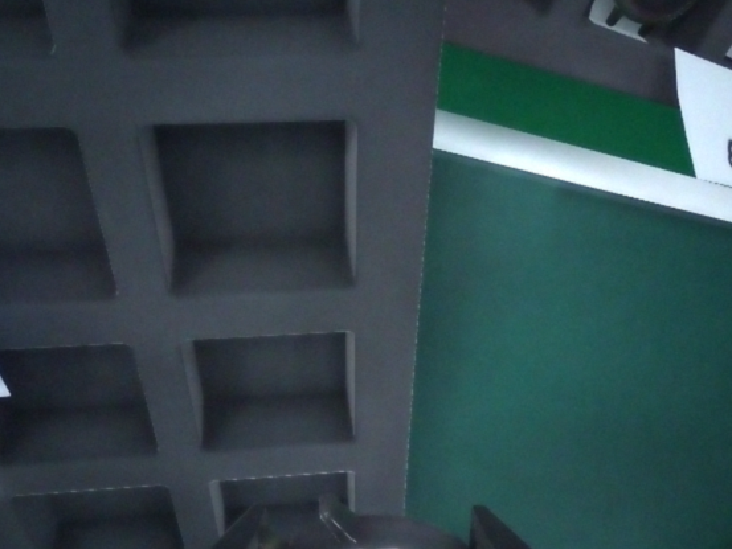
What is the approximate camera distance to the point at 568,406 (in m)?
0.329

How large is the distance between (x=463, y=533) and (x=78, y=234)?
25.1 cm

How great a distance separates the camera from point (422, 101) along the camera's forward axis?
0.187 m

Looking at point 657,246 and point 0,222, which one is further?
point 657,246

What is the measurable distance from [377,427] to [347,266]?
6.6 centimetres

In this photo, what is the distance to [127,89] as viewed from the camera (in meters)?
0.175

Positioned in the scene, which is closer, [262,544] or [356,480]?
[262,544]

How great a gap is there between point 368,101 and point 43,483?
0.175m

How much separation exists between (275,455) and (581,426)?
5.83 inches

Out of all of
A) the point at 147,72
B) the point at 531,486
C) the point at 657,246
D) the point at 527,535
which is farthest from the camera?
the point at 527,535

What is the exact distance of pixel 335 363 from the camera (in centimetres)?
27.7

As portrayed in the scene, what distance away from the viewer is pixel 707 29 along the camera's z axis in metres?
0.312

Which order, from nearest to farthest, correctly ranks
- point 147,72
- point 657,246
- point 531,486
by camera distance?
point 147,72
point 657,246
point 531,486

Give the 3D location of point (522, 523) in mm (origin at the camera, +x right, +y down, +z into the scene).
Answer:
(79, 127, 384)

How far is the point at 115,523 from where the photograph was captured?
31.4 centimetres

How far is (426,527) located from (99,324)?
0.122 m

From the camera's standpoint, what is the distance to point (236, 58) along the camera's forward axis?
174 mm

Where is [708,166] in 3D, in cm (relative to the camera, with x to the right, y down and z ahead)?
(14.0, -4.4, 31.2)

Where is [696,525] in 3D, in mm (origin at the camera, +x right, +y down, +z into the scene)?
(179, 136, 409)

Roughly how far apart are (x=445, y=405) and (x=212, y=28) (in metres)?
0.188

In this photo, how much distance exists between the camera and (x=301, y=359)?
0.273 m

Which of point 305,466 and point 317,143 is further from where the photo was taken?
point 305,466

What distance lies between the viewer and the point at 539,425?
0.334 metres
